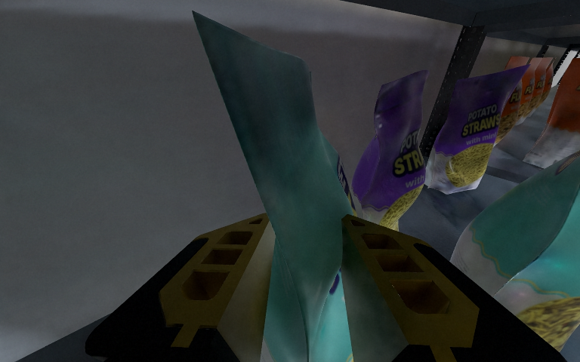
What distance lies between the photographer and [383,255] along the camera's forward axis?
0.199 feet

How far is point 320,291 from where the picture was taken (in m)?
0.07

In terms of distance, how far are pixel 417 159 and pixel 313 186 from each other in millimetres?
243

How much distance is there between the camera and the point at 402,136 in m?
0.21

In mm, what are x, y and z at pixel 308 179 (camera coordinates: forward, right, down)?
(68, 7, -1)

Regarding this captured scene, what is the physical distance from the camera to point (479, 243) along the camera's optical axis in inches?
7.88

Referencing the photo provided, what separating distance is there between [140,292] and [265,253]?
4.2cm

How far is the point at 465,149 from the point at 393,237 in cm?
51.1

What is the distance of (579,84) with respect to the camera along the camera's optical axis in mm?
481

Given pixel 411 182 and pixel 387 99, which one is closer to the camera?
pixel 387 99

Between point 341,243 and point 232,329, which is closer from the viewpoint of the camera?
point 232,329

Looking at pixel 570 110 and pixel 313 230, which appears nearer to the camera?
pixel 313 230

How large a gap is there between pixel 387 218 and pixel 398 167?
0.07 metres

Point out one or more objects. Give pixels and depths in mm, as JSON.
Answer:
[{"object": "purple pouch", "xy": [396, 118], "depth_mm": 195}, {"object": "purple snack bag", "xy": [464, 129], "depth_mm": 411}]

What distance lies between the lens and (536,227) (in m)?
0.15

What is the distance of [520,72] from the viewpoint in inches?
15.69

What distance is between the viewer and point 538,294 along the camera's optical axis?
0.528 feet

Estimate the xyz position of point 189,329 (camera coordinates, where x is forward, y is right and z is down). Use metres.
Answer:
(0.038, -0.020, 0.030)
